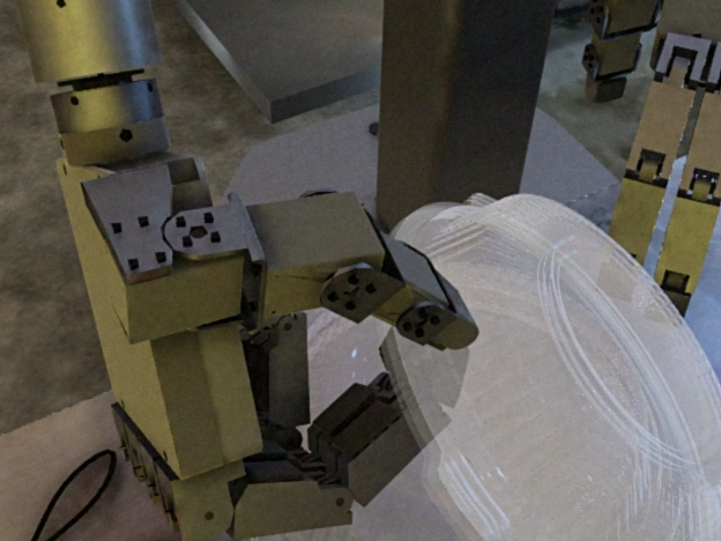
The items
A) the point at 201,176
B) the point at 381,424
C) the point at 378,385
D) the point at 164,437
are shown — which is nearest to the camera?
the point at 201,176

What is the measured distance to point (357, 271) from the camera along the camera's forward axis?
1.068ft

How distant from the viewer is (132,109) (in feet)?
1.229

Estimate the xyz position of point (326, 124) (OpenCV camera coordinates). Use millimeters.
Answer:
(-50, -220, 1425)

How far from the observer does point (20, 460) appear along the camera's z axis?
0.549 m

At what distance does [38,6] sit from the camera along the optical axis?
0.359 metres

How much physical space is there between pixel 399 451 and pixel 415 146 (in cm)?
72.7

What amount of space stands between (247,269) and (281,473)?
102 mm

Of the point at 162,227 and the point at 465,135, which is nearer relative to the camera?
the point at 162,227

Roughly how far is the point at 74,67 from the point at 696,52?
1.143 feet

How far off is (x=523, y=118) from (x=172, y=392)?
2.659 feet

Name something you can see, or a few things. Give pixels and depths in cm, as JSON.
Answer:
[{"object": "clear plastic lid", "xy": [664, 447], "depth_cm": 41.9}]

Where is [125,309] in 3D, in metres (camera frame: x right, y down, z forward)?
(-0.076, 0.013, 0.312)

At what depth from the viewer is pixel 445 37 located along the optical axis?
95.3 cm

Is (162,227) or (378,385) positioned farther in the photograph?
(378,385)

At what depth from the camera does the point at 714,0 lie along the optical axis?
1.804ft

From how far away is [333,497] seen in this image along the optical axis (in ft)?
1.308

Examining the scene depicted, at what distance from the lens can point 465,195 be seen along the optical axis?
1135mm
